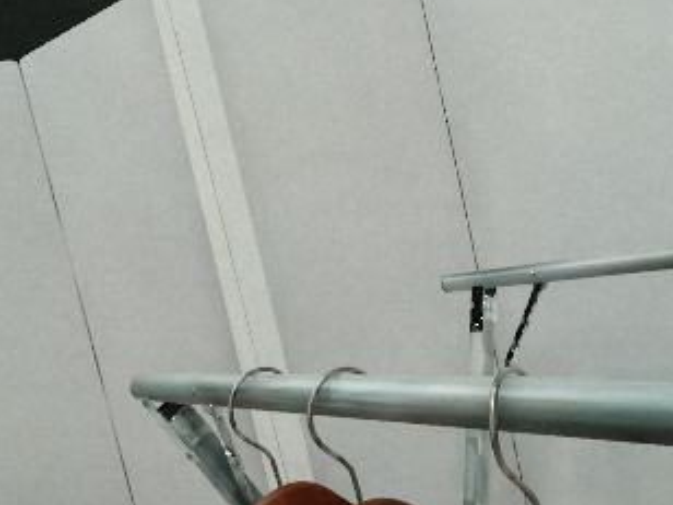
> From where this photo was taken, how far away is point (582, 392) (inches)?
10.4
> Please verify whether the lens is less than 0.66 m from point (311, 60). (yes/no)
No
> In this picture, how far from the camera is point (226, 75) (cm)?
114.6
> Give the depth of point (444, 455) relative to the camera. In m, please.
1.168
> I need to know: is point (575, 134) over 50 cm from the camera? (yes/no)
Yes
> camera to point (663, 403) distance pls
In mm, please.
234
